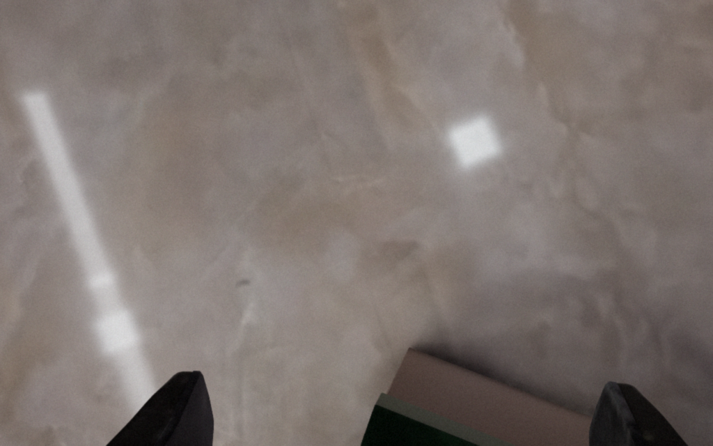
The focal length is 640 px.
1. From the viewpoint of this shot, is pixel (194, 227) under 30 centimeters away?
Yep.
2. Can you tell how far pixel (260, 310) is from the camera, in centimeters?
23.1 centimeters.
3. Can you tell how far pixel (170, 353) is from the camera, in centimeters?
23.5 centimeters.
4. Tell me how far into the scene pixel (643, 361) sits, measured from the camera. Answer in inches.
8.3 inches.
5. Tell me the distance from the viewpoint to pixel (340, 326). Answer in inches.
8.9 inches.
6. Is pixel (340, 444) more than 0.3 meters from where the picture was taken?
Nope.
